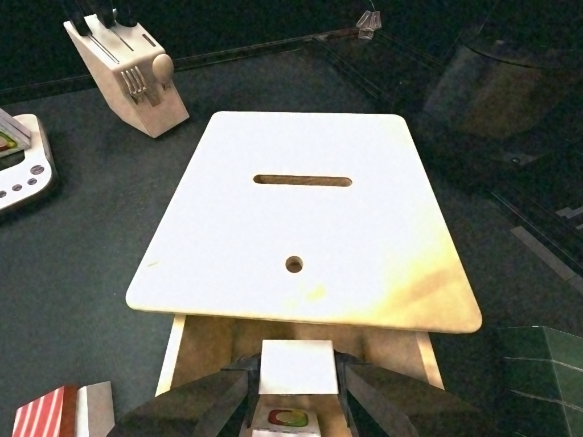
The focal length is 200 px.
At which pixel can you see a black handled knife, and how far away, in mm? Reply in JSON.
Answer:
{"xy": [80, 27], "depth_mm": 209}

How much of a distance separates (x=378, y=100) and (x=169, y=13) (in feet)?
1.464

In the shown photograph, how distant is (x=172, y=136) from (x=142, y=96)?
6.2cm

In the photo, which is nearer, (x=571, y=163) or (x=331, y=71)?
(x=571, y=163)

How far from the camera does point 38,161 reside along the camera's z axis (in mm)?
245

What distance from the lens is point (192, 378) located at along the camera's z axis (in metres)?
0.095

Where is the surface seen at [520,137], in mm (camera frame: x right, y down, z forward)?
(276, -98, 238)

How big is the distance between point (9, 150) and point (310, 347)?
16.70 inches

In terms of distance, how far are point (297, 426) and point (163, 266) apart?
0.115 metres

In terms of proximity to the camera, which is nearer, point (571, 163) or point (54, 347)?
point (54, 347)

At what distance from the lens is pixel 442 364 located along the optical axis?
0.157 metres

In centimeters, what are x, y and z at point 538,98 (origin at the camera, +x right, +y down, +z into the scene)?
(24.8, -12.1, 19.7)

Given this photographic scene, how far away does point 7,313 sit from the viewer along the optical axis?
184 mm

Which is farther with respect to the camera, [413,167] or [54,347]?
[54,347]

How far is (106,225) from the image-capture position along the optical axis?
0.764ft

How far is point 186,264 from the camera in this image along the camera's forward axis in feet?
0.302

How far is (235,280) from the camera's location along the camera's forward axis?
0.088 metres

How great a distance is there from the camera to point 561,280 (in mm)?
190
